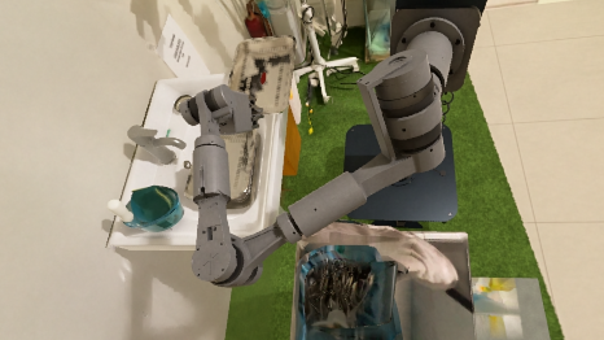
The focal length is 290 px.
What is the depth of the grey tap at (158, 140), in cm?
90.5
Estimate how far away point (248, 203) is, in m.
0.954
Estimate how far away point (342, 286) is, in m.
0.684
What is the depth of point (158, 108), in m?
1.010
